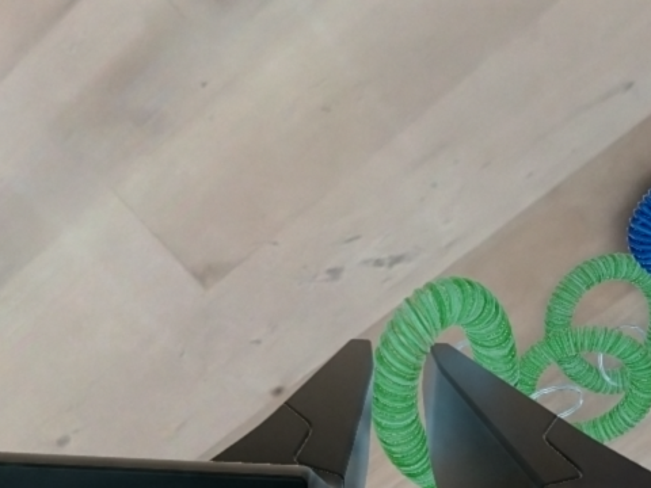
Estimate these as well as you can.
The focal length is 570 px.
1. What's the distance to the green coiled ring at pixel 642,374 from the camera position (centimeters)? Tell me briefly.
Maybe 18.5 cm.
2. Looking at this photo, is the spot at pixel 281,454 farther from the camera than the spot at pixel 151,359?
No.
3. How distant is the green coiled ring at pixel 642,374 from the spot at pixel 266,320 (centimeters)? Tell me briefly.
roughly 12.6 cm
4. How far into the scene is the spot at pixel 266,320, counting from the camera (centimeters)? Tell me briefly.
20.3 cm, roughly.
